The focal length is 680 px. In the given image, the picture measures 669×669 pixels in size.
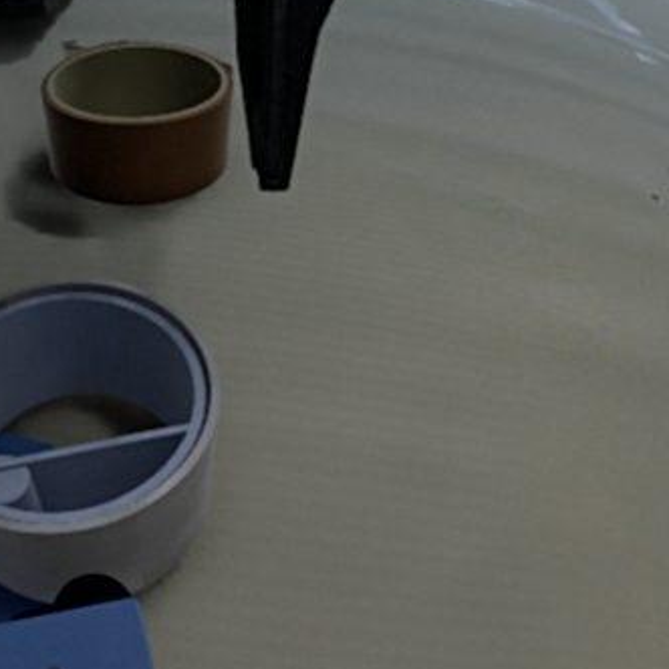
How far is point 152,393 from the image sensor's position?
20.7 centimetres

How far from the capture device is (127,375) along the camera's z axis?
0.206 meters

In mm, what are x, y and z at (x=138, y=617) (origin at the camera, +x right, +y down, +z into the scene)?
(-39, 57, 124)

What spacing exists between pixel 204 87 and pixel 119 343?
0.586 ft

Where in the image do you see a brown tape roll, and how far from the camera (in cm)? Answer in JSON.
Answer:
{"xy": [121, 152], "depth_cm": 27.0}

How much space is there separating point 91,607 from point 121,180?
204 millimetres

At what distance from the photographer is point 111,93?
0.328 m

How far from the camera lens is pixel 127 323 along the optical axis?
18.8 cm

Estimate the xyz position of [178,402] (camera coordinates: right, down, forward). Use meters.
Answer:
(-0.046, 0.020, 0.195)

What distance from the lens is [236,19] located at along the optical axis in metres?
0.176

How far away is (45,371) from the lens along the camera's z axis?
0.200 metres

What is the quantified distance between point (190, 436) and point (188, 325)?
3.4 cm

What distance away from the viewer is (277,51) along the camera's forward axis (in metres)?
0.139

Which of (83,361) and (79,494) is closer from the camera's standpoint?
(79,494)

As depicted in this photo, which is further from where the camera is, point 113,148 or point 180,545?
point 113,148

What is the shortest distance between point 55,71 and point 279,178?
196mm

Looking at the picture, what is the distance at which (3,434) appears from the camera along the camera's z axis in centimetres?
19.8

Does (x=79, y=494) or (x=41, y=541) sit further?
(x=79, y=494)
